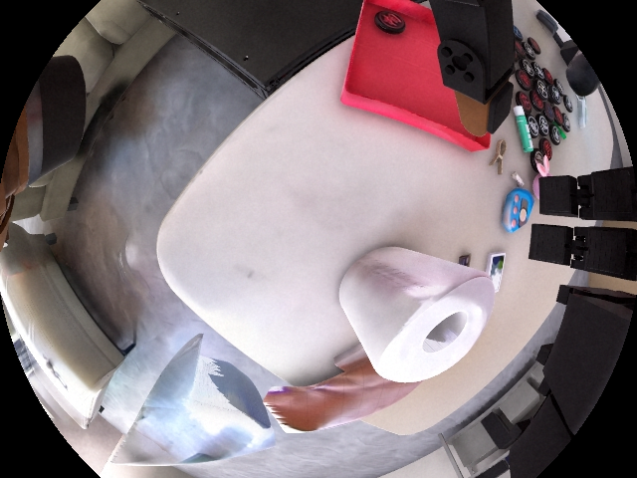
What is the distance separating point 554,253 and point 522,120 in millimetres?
304

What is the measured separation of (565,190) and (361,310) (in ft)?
0.618

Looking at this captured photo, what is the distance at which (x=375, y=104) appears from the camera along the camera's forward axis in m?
0.201

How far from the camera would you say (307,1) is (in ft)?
0.744

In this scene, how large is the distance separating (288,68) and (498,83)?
0.318 meters

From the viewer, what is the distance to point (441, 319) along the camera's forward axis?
0.141 meters

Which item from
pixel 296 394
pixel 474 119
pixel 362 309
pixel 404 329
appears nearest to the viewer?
pixel 474 119

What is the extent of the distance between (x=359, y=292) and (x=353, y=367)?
143 mm

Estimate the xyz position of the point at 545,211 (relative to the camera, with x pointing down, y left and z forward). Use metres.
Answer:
(-0.017, -0.139, 0.084)

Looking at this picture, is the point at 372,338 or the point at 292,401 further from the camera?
the point at 292,401

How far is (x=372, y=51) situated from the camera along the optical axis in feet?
0.673

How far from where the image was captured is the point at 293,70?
0.286m

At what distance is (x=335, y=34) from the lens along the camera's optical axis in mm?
253

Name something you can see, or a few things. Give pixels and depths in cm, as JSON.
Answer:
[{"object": "white paper roll", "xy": [397, 305], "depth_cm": 16.0}, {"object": "pinkish-brown pouch", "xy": [352, 393], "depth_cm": 24.5}, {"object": "blue gadget", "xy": [516, 198], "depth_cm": 23.7}, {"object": "green glue stick", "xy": [527, 143], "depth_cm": 22.1}]

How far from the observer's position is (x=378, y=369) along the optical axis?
149 mm

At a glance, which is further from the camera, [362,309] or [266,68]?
[266,68]

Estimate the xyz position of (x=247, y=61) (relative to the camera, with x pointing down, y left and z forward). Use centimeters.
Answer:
(-27.2, 10.9, 25.3)

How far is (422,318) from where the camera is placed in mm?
140
